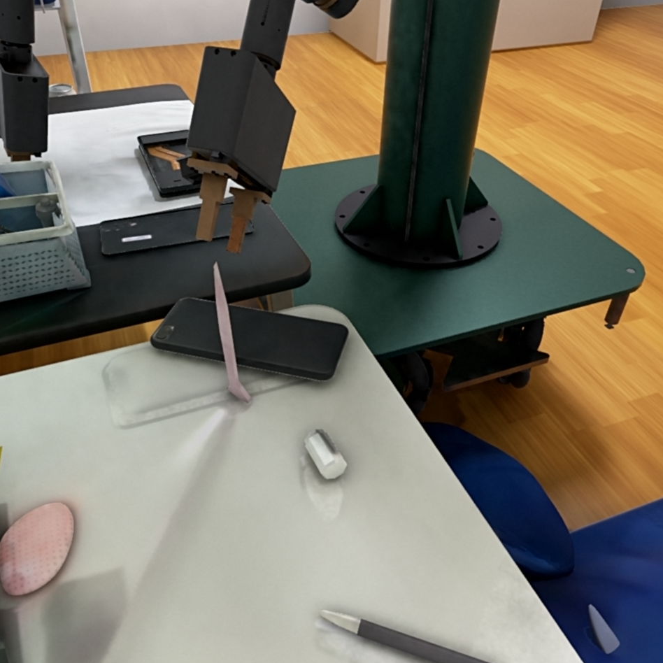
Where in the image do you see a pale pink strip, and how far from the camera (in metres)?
[223, 312], 0.476 metres

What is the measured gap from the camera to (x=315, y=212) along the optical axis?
0.98 meters

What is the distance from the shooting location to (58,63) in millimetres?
2313

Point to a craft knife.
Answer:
(368, 629)

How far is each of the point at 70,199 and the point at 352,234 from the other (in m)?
0.38

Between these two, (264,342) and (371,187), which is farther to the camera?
(371,187)

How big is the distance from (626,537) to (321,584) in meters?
0.52

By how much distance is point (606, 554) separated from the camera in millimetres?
729

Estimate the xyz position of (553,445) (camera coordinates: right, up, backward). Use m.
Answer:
(0.332, -0.170, -0.948)

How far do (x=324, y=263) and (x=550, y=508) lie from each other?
42.1 cm

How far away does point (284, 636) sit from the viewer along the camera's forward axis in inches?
14.90

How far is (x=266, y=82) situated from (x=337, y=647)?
0.46 metres

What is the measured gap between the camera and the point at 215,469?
0.47 m

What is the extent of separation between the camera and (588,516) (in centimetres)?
85.2

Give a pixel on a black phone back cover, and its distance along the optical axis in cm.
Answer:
[121,243], 72.9 cm

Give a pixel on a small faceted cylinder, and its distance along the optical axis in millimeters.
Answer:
(331, 457), 458 millimeters

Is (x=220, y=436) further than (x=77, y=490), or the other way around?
(x=220, y=436)

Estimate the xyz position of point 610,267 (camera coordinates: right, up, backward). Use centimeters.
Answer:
(38.5, 8.8, -87.5)

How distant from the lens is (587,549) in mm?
750

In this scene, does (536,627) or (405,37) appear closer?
(536,627)

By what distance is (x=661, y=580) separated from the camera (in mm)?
629
